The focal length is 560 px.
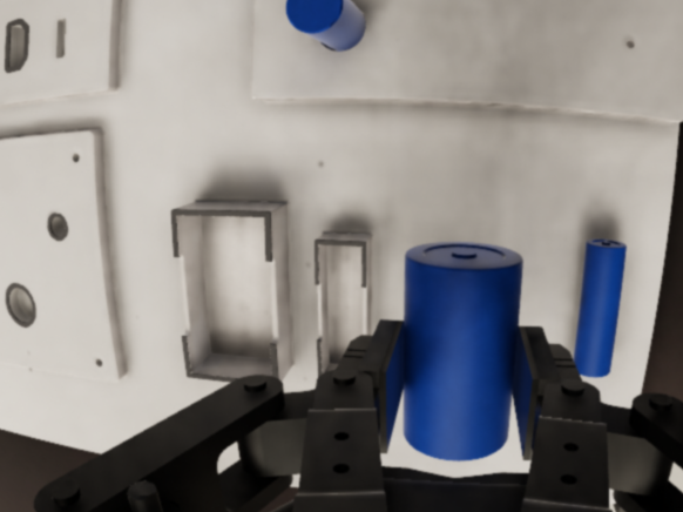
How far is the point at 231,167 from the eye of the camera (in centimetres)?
21.0

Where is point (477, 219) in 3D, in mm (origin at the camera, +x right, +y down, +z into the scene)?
(48, -13, 195)

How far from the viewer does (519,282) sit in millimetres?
145

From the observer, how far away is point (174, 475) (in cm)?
8.9

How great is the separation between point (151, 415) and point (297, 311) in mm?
95

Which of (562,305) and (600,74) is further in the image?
(562,305)

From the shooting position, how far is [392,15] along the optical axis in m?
0.172

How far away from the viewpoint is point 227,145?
209mm

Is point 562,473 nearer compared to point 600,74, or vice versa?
point 562,473

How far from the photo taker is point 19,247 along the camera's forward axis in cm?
23.3

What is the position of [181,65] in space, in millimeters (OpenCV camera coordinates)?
(-64, -74, 205)

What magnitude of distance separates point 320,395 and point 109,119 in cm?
16.5

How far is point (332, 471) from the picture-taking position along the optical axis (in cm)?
7.7

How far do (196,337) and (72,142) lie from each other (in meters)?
0.097

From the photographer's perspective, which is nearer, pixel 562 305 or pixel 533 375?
pixel 533 375

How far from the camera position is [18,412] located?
0.271m

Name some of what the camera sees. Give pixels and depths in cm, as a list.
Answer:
- blue peg (332, 27): 14.5 cm
- thin blue cylinder (590, 337): 18.2 cm
- large blue cylinder (465, 376): 14.4 cm

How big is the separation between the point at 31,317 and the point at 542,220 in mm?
239
